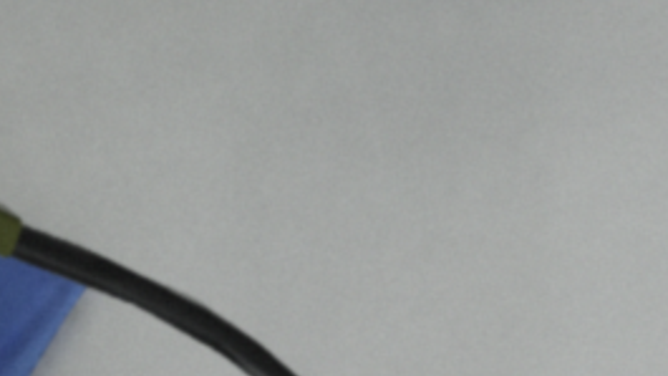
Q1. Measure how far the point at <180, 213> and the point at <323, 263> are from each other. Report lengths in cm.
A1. 6

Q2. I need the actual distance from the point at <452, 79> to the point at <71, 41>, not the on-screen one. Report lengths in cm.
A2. 14

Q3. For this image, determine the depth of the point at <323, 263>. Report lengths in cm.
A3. 126

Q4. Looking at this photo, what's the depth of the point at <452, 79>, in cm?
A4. 127

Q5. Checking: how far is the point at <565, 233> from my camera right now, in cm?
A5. 123

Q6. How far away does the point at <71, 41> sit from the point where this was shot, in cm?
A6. 134

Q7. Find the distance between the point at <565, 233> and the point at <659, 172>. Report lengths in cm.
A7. 3

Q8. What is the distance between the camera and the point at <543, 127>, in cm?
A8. 125

